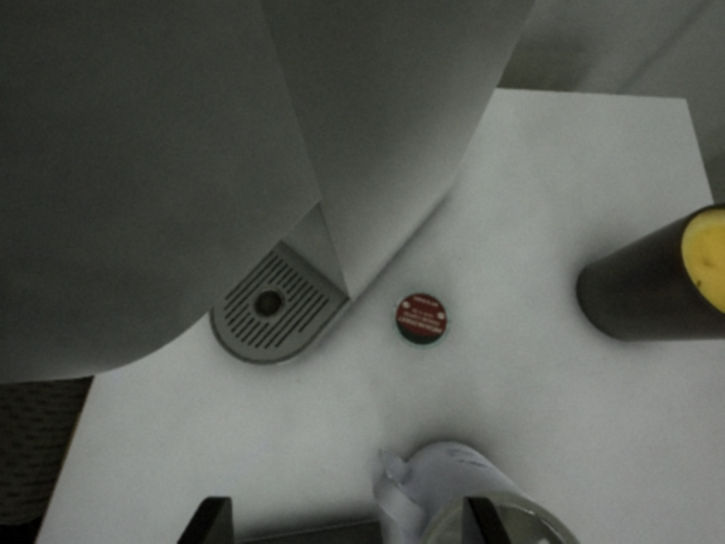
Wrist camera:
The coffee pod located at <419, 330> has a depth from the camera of nine inches.
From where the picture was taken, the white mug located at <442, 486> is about seven inches away.
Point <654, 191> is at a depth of twelve inches.
